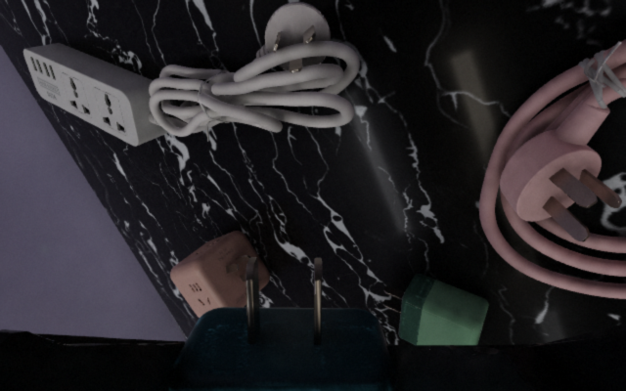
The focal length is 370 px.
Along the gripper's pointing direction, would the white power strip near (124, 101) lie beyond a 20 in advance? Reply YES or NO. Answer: NO
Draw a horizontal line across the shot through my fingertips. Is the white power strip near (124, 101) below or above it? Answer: above
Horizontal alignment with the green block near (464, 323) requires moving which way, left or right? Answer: right
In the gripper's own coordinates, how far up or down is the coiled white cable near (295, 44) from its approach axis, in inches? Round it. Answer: 3 in up
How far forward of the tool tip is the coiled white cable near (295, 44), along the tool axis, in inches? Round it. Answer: about 5 in
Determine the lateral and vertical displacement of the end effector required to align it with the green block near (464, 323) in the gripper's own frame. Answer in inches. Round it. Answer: 4 in right; 3 in down
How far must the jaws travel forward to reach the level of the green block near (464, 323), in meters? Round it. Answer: about 0.10 m
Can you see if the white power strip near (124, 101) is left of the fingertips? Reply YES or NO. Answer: YES
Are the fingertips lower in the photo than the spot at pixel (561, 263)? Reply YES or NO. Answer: YES
